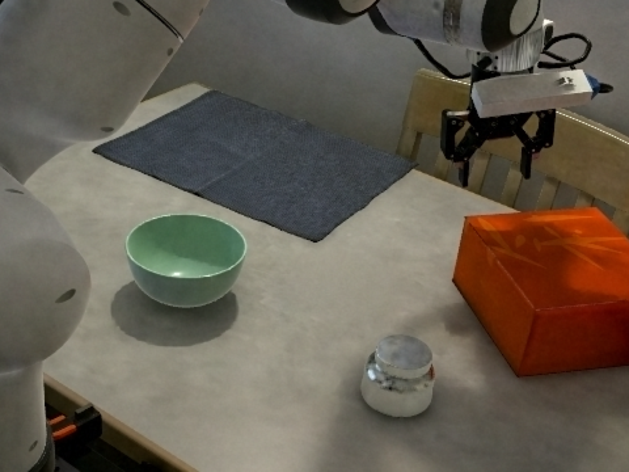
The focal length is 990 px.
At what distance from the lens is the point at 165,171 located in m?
1.540

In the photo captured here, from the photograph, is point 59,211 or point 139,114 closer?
point 59,211

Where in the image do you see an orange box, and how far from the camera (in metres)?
(579,295), 1.165 metres

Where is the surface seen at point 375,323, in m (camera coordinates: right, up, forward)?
(0.078, -0.111, 1.256)

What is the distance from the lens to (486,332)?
1259 millimetres

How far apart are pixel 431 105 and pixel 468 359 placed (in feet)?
1.841

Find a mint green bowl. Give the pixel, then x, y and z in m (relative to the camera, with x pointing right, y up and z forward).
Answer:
[155, 256], at (-0.208, -0.027, 1.292)

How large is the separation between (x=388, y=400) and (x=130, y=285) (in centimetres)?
38.7

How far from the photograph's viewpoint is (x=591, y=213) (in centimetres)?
134.1

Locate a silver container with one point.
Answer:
[384, 384]

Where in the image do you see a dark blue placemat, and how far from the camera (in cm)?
(307, 173), 157.8 cm

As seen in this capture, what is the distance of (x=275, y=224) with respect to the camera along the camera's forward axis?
4.710 feet

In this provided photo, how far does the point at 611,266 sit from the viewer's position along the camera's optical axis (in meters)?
1.227

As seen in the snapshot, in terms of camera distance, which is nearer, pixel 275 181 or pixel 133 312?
pixel 133 312

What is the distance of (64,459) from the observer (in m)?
1.005

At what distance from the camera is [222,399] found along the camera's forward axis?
3.632 ft

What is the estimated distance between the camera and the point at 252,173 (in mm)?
1561

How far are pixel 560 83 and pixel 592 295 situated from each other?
254mm

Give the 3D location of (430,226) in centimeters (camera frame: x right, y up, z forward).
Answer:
(17.4, 1.5, 147.8)

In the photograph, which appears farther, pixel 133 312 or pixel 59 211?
pixel 59 211

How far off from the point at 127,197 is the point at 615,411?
2.465 ft

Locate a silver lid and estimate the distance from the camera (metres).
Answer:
[412,365], 1.088 metres
